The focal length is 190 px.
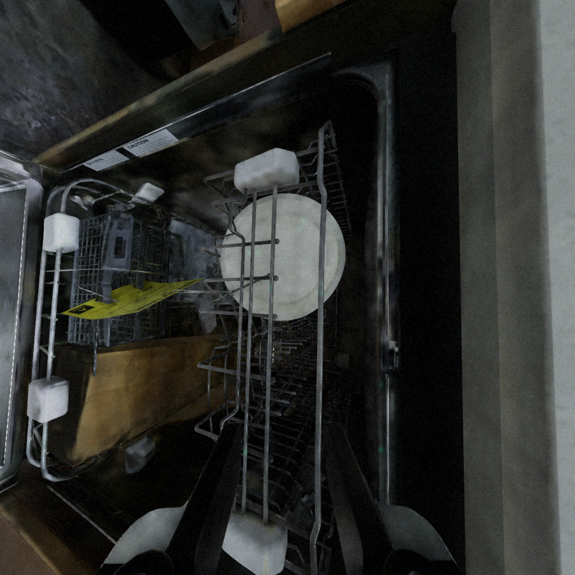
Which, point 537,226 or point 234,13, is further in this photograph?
point 234,13

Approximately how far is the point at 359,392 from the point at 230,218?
0.683 m

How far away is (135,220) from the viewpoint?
14.20 inches

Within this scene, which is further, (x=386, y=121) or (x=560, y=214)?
(x=386, y=121)

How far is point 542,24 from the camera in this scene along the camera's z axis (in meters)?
0.086

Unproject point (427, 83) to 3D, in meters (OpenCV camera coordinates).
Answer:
(0.121, -0.177, 0.163)

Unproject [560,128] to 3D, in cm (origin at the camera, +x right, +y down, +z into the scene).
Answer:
(12.0, -7.0, 8.2)

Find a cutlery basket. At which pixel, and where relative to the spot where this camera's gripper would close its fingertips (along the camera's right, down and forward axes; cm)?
[117, 267], offset (-28.0, -9.8, 23.5)

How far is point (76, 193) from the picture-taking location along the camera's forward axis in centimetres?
38.6

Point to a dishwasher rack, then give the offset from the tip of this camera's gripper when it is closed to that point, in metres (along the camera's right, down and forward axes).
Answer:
(261, 549), offset (-0.021, 0.166, 0.089)

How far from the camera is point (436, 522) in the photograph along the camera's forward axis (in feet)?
0.484

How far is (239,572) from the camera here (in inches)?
8.85

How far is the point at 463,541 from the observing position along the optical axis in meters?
0.141

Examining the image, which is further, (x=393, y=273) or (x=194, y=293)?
(x=194, y=293)

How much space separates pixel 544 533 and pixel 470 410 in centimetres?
6.1

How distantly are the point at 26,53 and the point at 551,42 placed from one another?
977mm

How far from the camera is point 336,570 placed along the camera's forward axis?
0.228m

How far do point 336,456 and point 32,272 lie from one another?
21.56 inches

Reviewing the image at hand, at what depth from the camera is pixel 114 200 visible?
40.3 cm
